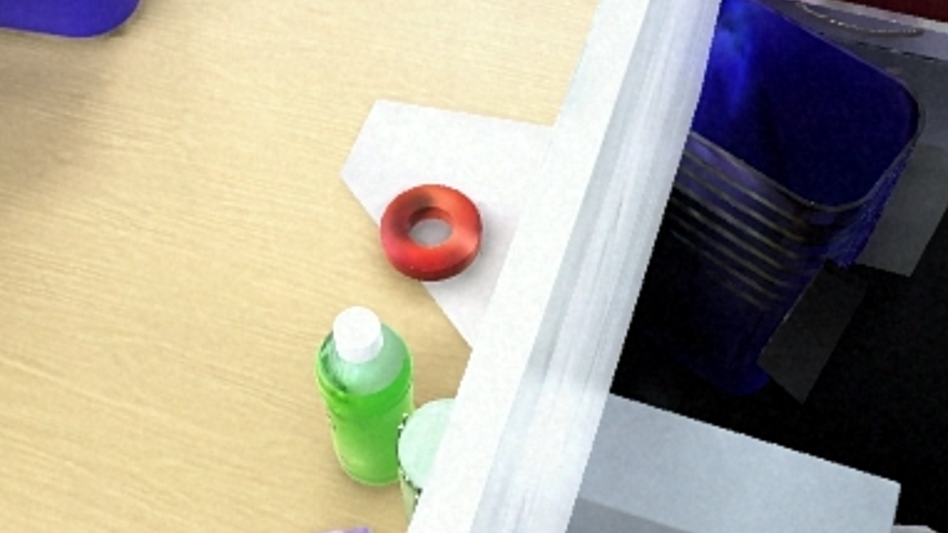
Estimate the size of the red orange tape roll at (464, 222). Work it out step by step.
Actual size ≈ 8.5 cm
Edge pixels: (380, 232), (482, 232)
Apparent size = 482 - 380 = 102 px
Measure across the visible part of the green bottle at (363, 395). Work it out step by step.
Actual size ≈ 6.2 cm
Edge pixels: (322, 398), (412, 393)
Apparent size = √((412 - 322)² + (398 - 393)²) = 90 px
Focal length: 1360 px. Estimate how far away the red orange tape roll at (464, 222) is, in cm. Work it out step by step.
Depth = focal length · actual size / apparent size = 1360 · 8.5 / 102 = 113.3 cm
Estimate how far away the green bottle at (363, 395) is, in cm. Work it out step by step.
Depth = focal length · actual size / apparent size = 1360 · 6.2 / 90 = 93.7 cm
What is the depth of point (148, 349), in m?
1.121
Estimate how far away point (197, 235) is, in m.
1.171
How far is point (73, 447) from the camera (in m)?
1.083
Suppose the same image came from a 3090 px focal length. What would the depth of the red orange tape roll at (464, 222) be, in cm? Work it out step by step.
Depth = focal length · actual size / apparent size = 3090 · 8.5 / 102 = 257.5 cm
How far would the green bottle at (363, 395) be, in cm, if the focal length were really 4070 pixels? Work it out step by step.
Depth = focal length · actual size / apparent size = 4070 · 6.2 / 90 = 280.4 cm
